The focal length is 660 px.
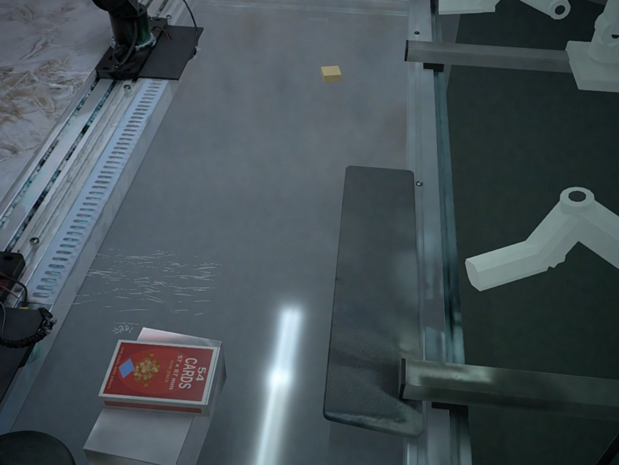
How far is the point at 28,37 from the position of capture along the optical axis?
1.164m

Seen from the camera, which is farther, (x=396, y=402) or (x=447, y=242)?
(x=447, y=242)

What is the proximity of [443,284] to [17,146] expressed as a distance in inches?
24.28

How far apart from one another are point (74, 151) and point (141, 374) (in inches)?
18.40

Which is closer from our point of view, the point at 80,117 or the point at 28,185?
the point at 28,185

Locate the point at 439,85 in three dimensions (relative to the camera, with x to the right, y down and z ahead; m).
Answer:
(0.212, -0.241, 1.079)

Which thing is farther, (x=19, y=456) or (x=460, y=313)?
(x=460, y=313)

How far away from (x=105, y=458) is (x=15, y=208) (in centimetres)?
42.0

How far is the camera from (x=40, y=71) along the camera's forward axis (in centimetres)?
108.0

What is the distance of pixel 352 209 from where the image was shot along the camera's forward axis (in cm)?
82.5

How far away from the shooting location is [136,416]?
55.5 cm

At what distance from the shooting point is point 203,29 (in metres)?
1.194

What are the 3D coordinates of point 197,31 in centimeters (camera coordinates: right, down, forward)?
(-19.6, -35.1, 115.1)

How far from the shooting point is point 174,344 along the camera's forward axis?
586 mm

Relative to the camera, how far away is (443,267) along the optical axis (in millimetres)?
789

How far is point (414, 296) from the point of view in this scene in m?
0.721

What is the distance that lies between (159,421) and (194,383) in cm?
4.2
